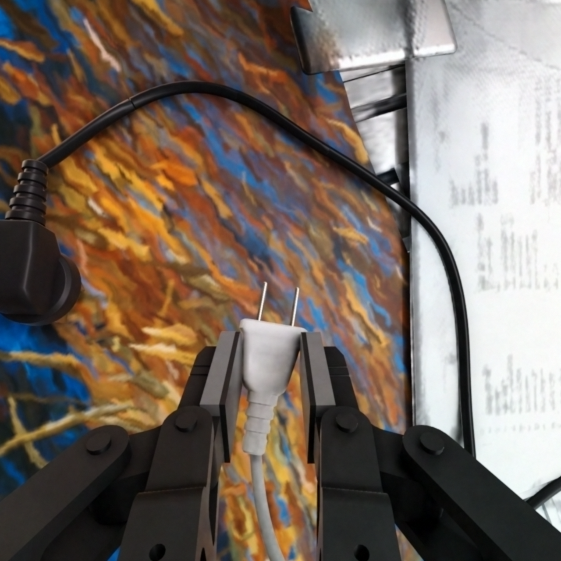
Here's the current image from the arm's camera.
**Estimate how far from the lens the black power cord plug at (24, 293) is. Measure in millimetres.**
127 millimetres

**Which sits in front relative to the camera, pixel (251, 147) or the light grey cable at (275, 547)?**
the light grey cable at (275, 547)

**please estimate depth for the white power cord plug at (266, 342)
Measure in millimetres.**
126 millimetres

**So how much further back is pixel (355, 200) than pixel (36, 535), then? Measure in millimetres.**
137 millimetres

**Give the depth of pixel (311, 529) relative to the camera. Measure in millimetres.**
188 millimetres

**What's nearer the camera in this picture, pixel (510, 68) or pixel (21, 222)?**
pixel (21, 222)

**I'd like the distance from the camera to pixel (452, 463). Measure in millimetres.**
75 millimetres

